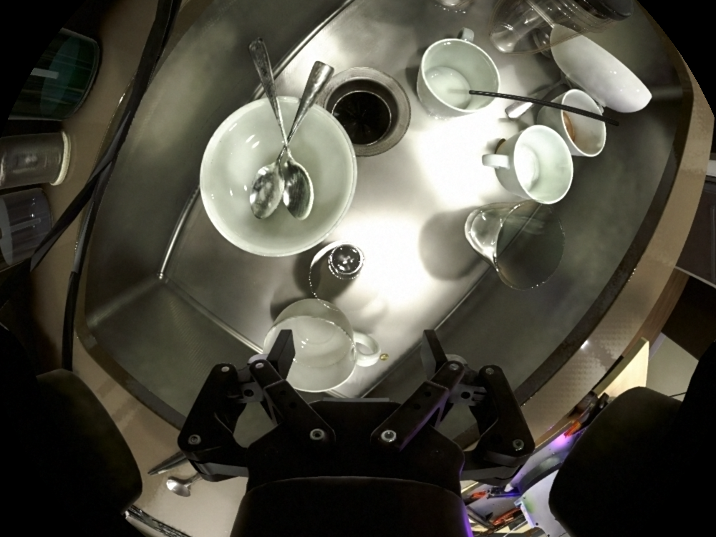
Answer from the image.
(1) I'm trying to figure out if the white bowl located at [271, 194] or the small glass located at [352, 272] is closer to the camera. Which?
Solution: white bowl
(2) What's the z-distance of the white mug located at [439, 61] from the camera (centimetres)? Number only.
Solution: 20.3
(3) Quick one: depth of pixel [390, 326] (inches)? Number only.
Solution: 14.3
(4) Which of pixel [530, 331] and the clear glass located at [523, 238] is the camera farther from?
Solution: clear glass located at [523, 238]
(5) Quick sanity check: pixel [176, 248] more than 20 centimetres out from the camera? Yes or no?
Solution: Yes
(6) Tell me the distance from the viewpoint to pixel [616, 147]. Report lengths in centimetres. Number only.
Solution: 21.1
